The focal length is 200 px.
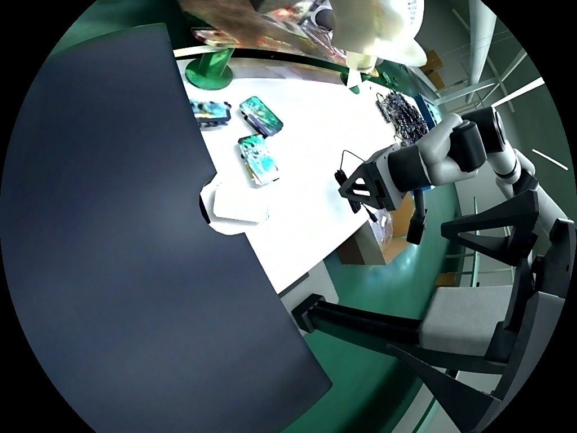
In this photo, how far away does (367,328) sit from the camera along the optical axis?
0.558 m

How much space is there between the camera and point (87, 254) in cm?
7.2

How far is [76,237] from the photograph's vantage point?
6.9cm

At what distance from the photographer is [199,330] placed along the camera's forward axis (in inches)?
4.09

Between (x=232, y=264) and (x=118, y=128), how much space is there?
12.3 centimetres

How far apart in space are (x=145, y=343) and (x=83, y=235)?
7.5 cm

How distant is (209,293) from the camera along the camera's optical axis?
11.3cm

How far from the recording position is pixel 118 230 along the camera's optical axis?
0.284 ft

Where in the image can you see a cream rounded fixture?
(362, 42)

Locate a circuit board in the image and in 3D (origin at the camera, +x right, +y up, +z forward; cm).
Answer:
(267, 119), at (-2.9, 13.5, 25.4)

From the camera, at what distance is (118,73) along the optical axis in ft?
0.280

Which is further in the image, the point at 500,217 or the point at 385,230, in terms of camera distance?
the point at 385,230

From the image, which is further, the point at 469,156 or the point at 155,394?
the point at 469,156

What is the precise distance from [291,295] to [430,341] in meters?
0.658

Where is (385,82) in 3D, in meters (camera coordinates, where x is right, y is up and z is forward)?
(0.423, 0.588, 0.662)

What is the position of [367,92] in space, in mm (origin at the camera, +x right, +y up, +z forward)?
(247, 385, 505)

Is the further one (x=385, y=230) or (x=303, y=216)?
(x=385, y=230)

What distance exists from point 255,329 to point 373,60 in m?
0.343

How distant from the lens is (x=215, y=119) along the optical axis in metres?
0.212
